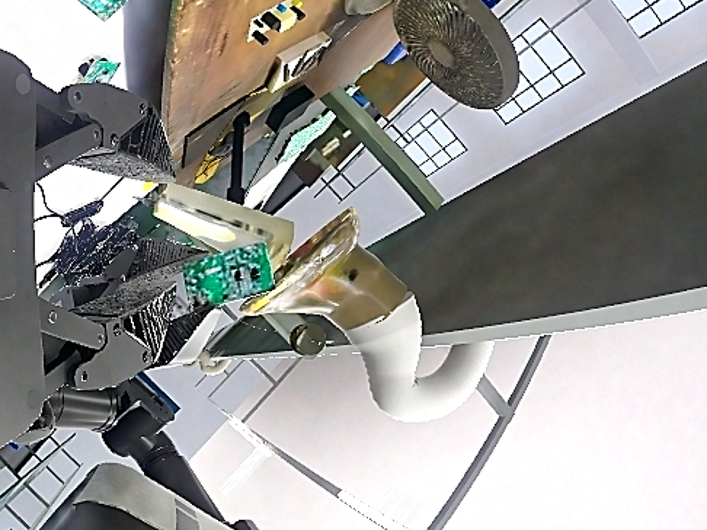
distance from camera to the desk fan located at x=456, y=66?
396 millimetres.
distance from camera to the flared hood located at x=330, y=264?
400 millimetres.
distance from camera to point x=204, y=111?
373 millimetres.
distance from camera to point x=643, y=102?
475 millimetres.
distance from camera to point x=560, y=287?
339 millimetres.
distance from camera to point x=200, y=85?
317 millimetres.
